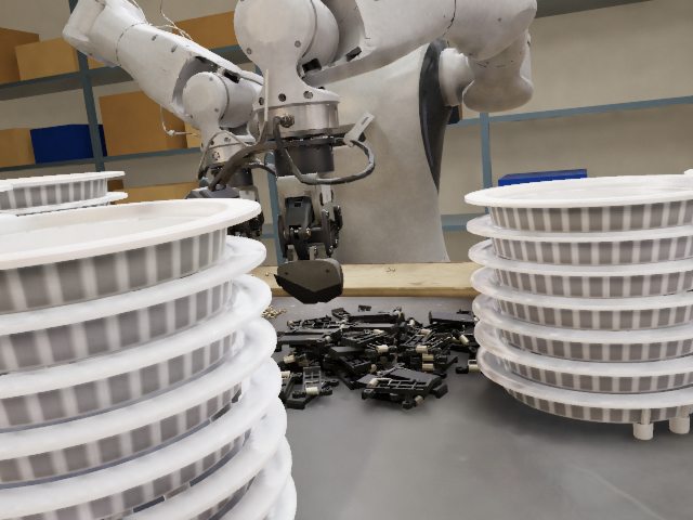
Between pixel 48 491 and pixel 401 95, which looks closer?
pixel 48 491

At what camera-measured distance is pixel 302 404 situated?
1.568 feet

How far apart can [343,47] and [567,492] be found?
1.470ft

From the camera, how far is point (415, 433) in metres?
0.422

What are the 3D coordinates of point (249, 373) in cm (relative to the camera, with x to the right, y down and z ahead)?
(-3.9, 4.5, 24.9)

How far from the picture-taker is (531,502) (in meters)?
0.332

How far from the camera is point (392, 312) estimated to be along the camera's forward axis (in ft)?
1.911

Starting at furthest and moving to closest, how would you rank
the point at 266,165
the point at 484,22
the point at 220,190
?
the point at 266,165, the point at 484,22, the point at 220,190

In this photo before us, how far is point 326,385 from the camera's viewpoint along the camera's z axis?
512 millimetres

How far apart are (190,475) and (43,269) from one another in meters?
0.098

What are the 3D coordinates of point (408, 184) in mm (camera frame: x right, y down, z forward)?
(107, -130, 1079)

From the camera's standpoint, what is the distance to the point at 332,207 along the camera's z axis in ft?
2.031

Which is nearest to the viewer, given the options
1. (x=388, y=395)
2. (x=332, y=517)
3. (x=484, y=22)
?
(x=332, y=517)

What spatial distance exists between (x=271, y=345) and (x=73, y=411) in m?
0.086

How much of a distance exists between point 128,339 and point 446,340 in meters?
0.358

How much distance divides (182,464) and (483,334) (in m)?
0.281

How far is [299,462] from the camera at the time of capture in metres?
0.399

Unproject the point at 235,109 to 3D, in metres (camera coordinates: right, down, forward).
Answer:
(-0.162, -0.218, 0.912)

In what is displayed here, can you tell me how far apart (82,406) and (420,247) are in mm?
949

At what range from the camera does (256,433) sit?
28.1cm

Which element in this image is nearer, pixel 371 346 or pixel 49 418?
pixel 49 418

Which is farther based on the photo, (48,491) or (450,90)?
(450,90)

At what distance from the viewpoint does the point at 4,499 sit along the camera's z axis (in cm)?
20.6
